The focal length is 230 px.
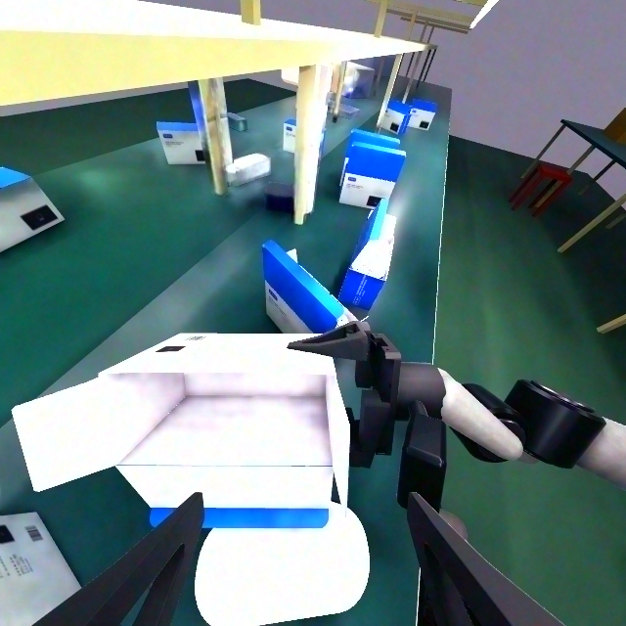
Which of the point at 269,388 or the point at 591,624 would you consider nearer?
the point at 269,388

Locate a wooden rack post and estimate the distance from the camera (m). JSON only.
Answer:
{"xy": [309, 114], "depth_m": 0.515}

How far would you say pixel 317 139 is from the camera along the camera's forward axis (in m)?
0.565

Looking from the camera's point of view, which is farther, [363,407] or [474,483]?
[474,483]

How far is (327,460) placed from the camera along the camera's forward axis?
19.1 centimetres

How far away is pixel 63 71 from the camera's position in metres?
0.156

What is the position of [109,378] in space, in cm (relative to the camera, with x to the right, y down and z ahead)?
(-16.1, 5.1, 17.8)

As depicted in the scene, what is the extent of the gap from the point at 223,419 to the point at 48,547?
0.851 feet

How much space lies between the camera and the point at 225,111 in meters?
0.642

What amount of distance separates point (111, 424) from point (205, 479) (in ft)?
0.294

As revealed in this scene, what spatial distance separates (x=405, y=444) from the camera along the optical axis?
0.131m

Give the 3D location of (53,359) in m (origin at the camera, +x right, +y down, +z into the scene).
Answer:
(-0.451, 0.081, 0.392)

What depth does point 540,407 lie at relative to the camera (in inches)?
8.22

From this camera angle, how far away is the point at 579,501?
1038 millimetres

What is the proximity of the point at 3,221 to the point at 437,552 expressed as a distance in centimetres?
89.0

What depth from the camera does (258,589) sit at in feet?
0.691

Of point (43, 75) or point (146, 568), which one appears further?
point (43, 75)

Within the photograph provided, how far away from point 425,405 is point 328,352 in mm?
99
